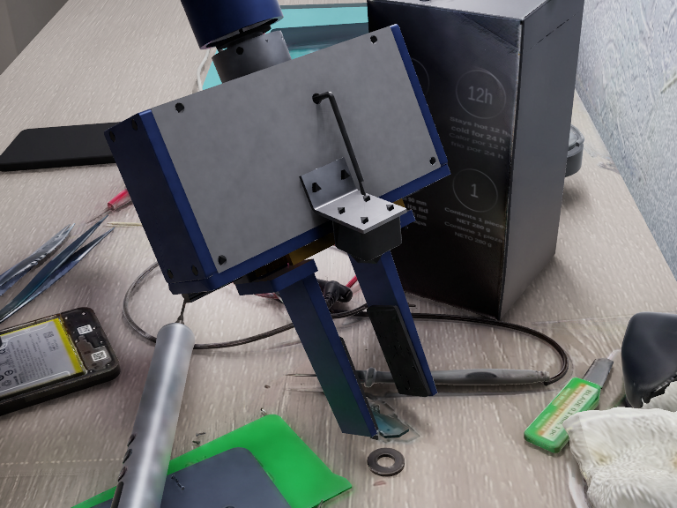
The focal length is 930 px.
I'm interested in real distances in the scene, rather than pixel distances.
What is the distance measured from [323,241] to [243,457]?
0.392ft

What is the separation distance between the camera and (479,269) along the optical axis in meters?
0.555

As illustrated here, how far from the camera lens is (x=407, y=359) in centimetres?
47.9

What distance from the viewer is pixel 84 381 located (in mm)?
523

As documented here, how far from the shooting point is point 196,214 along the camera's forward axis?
403 mm

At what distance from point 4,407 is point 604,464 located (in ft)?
1.038

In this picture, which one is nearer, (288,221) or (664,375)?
(288,221)

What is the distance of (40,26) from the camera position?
1.819 metres

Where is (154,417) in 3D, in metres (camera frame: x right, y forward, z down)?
(-0.093, 0.467, 0.082)

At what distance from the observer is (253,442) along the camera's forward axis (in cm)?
48.3

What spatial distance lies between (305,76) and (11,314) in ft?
0.899

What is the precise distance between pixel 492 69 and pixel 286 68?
0.119 metres

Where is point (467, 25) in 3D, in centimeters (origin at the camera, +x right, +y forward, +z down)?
(6.7, 48.4, -11.9)

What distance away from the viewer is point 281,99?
1.416 feet

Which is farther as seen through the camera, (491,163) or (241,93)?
(491,163)

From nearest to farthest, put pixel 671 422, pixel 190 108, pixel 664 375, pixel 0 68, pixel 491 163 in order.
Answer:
pixel 190 108, pixel 671 422, pixel 664 375, pixel 491 163, pixel 0 68

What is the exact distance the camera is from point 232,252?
1.348ft
